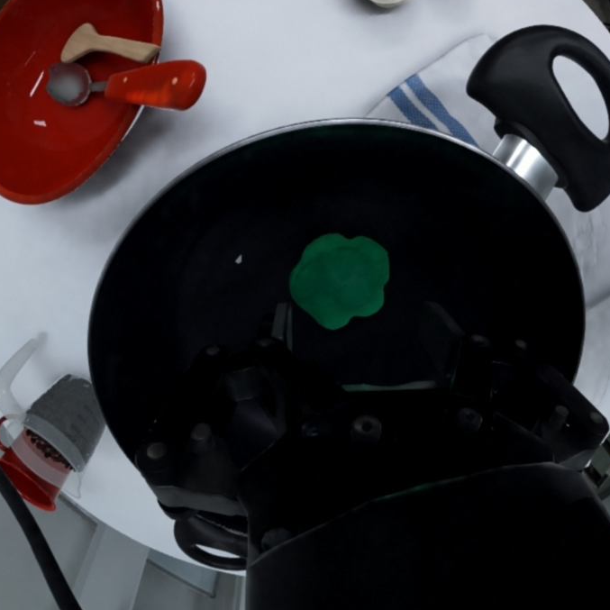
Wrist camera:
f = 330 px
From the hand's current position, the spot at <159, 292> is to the left.
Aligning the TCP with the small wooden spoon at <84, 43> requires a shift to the left.
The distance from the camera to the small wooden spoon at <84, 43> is 123mm.
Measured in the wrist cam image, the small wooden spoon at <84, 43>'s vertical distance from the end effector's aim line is 172mm up.
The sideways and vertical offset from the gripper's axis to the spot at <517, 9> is 126mm to the right and 215mm up.
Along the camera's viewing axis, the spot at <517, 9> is 128mm out.
